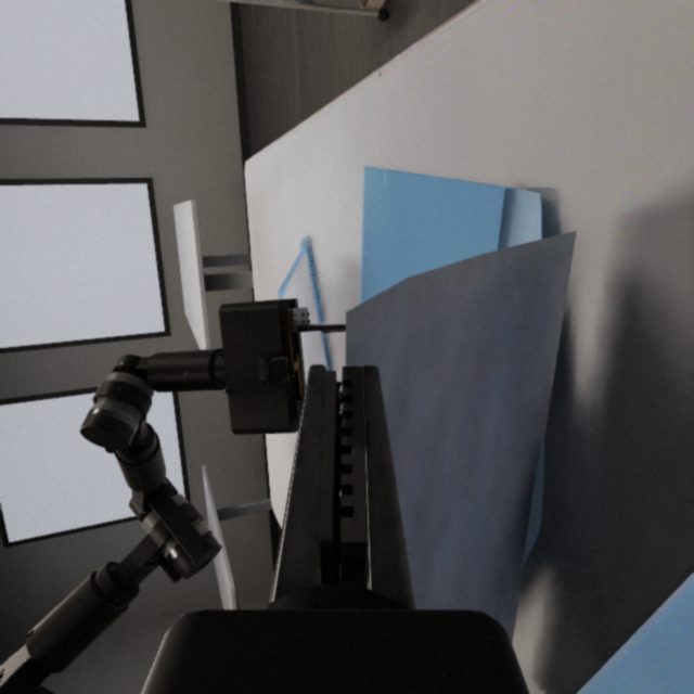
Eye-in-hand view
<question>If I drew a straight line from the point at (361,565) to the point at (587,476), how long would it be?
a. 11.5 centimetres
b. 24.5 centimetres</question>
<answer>b. 24.5 centimetres</answer>
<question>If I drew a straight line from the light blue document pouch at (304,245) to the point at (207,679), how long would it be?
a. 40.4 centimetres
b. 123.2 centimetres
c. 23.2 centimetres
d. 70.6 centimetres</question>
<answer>d. 70.6 centimetres</answer>
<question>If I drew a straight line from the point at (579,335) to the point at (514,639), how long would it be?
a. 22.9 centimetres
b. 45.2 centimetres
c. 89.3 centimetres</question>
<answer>a. 22.9 centimetres</answer>
